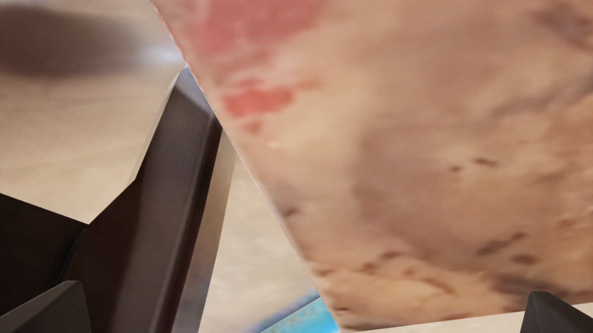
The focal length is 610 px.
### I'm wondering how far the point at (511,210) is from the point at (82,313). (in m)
around 0.215 meters

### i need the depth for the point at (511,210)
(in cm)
around 27.8 centimeters

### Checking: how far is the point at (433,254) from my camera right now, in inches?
around 12.0 inches

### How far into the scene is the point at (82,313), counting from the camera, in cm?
around 11.4 centimeters

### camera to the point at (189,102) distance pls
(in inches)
around 10.7 inches

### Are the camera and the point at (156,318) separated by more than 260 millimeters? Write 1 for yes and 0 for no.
0

